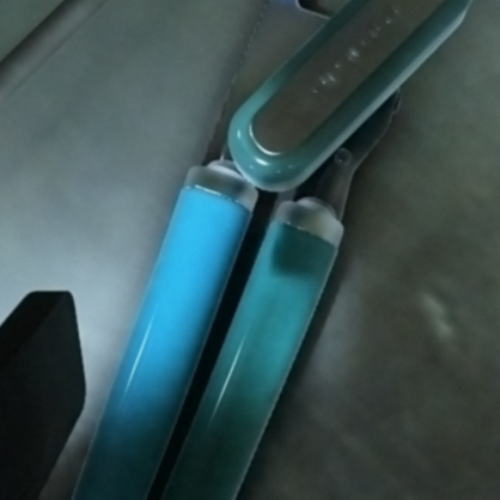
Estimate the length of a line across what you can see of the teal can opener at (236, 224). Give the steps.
True size ≈ 5.0 cm
Endpoints: (179, 197), (331, 269)
Size in the image = √((331 − 179)² + (269 − 197)²) = 168 px
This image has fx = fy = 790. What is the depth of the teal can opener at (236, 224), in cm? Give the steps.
Depth = focal length × true size ÷ size in the image = 790 × 5.0 ÷ 168 = 23.5 cm
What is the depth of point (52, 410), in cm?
11.8
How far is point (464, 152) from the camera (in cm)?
26.8
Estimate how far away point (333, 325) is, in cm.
25.6
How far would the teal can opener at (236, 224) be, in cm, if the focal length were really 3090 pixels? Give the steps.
Depth = focal length × true size ÷ size in the image = 3090 × 5.0 ÷ 168 = 92.0 cm
